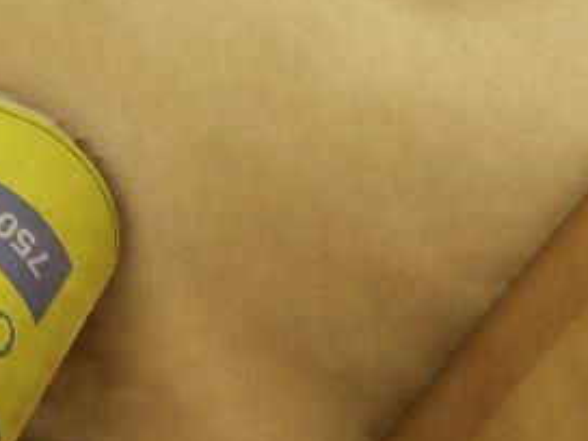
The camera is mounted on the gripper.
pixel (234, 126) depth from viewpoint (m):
0.379
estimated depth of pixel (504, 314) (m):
0.373
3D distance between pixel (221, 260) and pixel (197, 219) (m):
0.015
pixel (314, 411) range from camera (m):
0.420
